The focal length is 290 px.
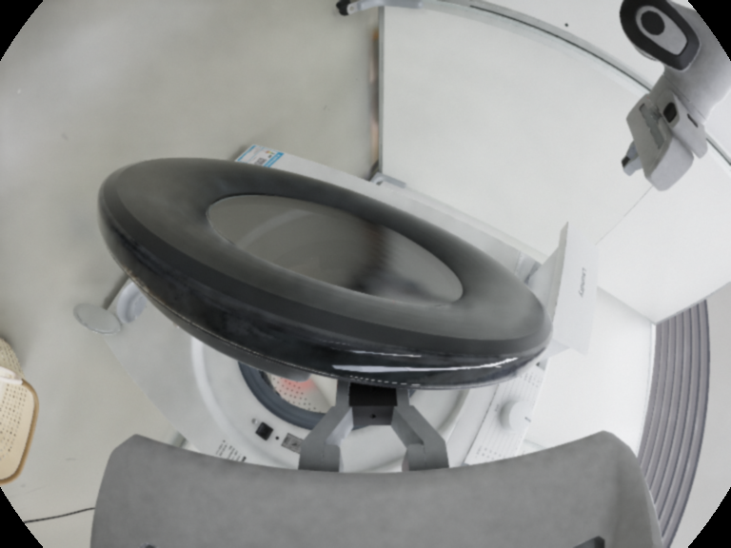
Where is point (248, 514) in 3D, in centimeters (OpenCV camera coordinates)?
(-3.4, 7.0, 5.9)

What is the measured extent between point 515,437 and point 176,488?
0.471m

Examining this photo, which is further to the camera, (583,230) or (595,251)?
(583,230)

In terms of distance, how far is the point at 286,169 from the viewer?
0.614 meters

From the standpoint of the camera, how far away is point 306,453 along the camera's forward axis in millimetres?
85

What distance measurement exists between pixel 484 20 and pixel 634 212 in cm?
89.7

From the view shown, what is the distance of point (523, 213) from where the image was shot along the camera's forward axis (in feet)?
3.860

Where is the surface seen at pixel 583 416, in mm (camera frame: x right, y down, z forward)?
(950, 619, 910)

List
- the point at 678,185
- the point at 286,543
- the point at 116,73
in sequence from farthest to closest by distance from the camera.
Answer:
the point at 678,185 > the point at 116,73 > the point at 286,543

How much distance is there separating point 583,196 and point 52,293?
1.631 meters

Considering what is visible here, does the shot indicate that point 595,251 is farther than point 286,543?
Yes

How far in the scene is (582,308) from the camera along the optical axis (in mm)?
336

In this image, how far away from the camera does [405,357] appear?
0.329ft

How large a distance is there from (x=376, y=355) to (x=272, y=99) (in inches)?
32.27

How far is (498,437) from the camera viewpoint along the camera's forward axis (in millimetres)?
367

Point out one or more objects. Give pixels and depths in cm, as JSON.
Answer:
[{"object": "washing machine door", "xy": [442, 297], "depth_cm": 26.4}]

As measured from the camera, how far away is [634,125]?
27.4 centimetres

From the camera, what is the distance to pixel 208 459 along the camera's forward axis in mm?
73
